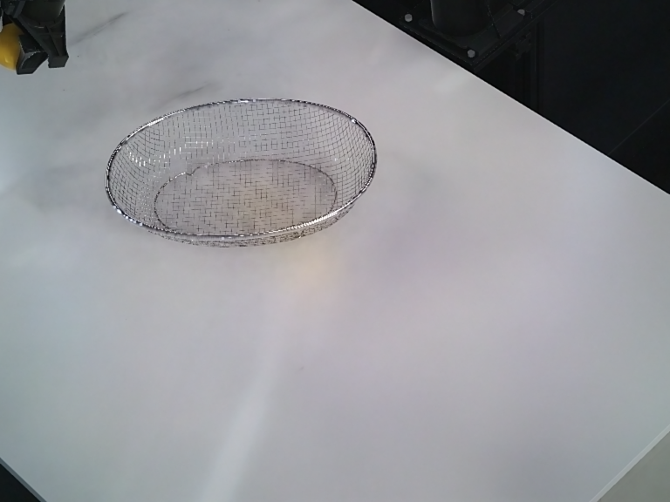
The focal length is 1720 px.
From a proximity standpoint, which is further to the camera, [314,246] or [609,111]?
[609,111]

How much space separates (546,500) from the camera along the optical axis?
1.695 metres

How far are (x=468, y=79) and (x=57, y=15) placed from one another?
1.636 feet

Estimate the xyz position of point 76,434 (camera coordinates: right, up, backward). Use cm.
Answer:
(-27.1, -19.2, -179.7)

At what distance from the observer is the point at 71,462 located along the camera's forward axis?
1775 mm

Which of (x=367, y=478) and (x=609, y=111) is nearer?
(x=367, y=478)

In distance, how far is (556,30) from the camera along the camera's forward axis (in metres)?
2.557

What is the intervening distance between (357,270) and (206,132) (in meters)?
0.264

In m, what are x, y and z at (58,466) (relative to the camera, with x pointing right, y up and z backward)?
(-0.286, -0.223, -1.773)

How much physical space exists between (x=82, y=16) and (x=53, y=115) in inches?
7.09

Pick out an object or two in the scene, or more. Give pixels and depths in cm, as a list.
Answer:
- silver wire mesh basket (133, 220): 189.4 cm

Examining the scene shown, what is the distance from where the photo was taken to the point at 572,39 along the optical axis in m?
2.609

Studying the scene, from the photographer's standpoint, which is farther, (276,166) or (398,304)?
(276,166)

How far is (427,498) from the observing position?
170.9 centimetres

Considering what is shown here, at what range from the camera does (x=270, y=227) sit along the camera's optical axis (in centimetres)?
194.8

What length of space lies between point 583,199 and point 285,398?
0.422 m

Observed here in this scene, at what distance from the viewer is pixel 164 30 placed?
2198 millimetres

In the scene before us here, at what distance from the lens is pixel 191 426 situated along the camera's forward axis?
1.791m
